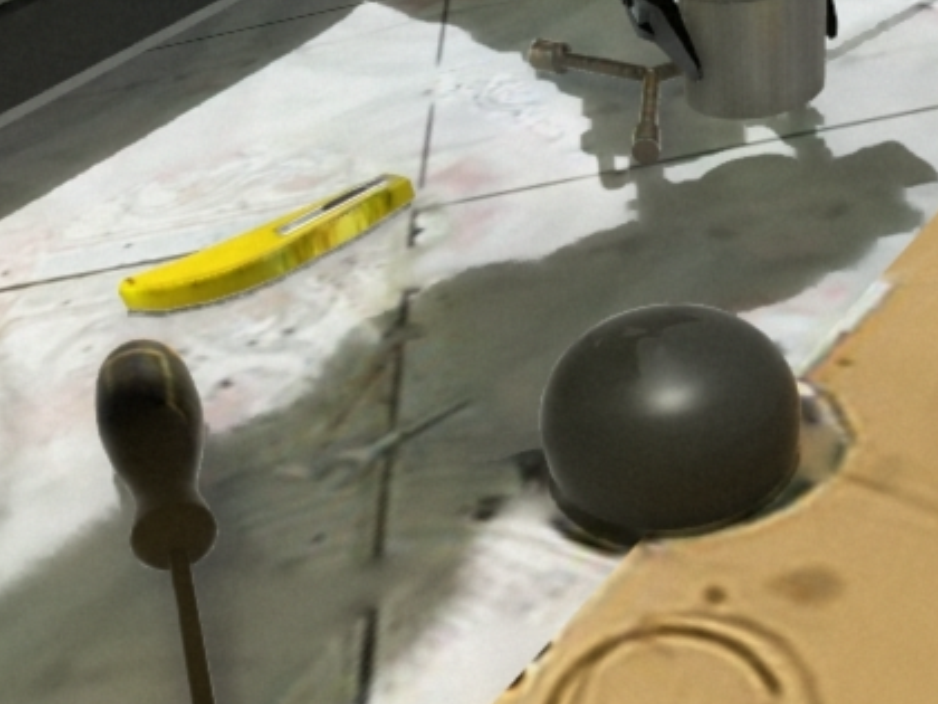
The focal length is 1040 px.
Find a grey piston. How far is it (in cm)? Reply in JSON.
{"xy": [742, 43], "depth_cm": 37.5}
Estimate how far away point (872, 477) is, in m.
0.298
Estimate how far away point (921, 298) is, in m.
0.353
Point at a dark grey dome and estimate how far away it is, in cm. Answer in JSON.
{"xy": [682, 436], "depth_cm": 28.3}
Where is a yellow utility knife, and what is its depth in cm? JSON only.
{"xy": [324, 226], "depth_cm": 45.7}
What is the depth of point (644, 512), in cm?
29.4
